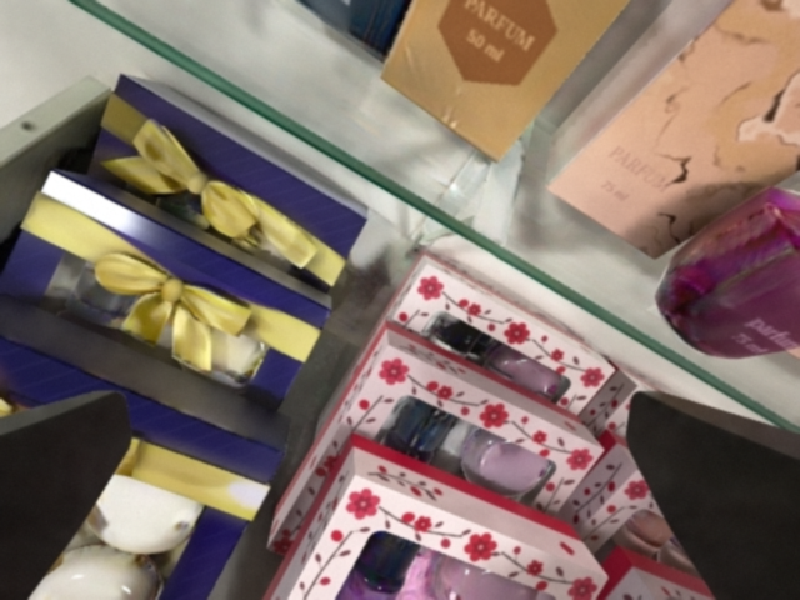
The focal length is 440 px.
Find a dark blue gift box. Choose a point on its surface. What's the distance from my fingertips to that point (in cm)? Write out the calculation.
Where the fingertips would meet: pixel (379, 421), depth ≈ 7.6 cm
Dark blue gift box: pixel (253, 348), depth ≈ 25.5 cm
Forward = object depth - fingertip depth = 25.5 - 7.6 = 17.9 cm
Right of the fingertips ≈ -8.2 cm
Down from the fingertips ≈ 0.7 cm
Straight-line distance = √(forward² + right² + down²) = √(17.9² + (-8.2)² + 0.7²) = 19.7 cm
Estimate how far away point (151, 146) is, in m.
0.24
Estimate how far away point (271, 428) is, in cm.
23.7
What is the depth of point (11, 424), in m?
0.06
